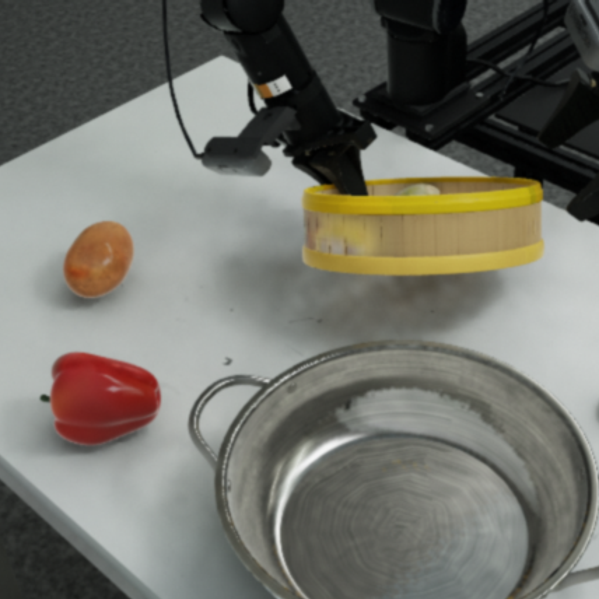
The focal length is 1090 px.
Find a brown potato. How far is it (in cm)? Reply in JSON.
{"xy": [94, 254], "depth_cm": 103.6}
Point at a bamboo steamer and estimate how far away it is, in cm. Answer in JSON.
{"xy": [440, 233], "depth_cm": 90.0}
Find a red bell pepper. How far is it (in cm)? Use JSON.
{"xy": [95, 391], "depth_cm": 87.6}
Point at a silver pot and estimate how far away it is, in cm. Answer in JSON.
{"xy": [325, 507], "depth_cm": 86.2}
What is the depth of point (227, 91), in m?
1.371
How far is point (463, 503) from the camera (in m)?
0.860
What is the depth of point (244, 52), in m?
0.983
